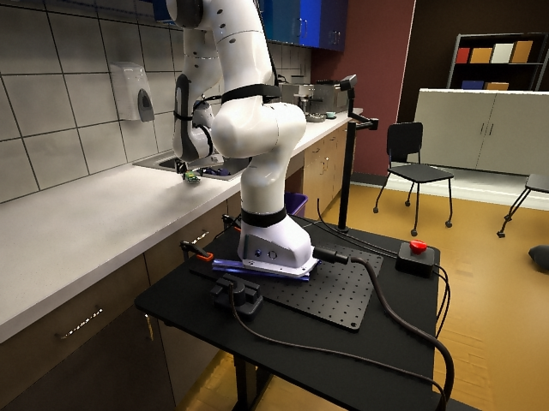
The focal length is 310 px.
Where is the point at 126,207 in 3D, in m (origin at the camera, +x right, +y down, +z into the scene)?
(-0.493, 0.007, 1.027)

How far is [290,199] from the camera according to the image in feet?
6.98

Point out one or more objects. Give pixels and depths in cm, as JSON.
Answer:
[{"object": "low cabinet door", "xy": [324, 200], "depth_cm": 274.3}, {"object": "cupboard door", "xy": [322, 38], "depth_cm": 257.8}]

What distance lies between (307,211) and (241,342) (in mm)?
1734

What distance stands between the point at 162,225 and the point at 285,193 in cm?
129.0

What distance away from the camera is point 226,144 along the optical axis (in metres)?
0.63

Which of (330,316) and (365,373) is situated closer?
(365,373)

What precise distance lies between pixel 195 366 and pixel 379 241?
0.89 metres

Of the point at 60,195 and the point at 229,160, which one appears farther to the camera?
the point at 229,160

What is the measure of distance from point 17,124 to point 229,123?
913mm

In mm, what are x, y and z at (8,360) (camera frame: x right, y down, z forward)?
(-529, 308, 613)

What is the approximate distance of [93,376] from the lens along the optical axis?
0.81m

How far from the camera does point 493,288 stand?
196.0 centimetres

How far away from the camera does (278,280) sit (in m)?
0.78

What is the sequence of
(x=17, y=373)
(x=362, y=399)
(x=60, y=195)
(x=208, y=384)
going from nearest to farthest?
(x=362, y=399), (x=17, y=373), (x=60, y=195), (x=208, y=384)

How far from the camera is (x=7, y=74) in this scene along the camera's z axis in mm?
1008

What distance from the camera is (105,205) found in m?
1.05

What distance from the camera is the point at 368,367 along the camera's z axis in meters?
0.57
